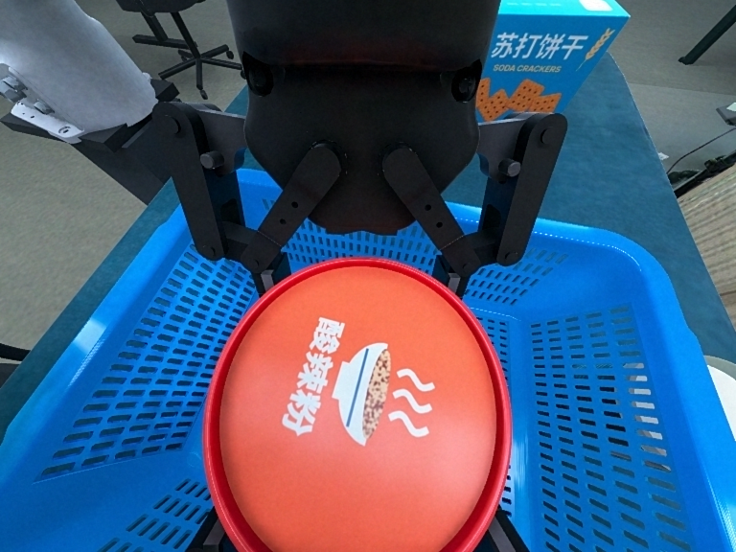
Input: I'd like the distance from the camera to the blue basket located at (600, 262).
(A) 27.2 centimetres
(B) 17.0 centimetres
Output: B
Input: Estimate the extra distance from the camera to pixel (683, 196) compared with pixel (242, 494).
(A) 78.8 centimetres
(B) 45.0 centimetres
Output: A
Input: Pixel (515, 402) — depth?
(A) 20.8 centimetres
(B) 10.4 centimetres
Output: A
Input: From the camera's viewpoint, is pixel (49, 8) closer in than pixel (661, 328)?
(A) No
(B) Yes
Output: A
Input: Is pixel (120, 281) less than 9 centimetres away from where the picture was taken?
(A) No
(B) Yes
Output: A
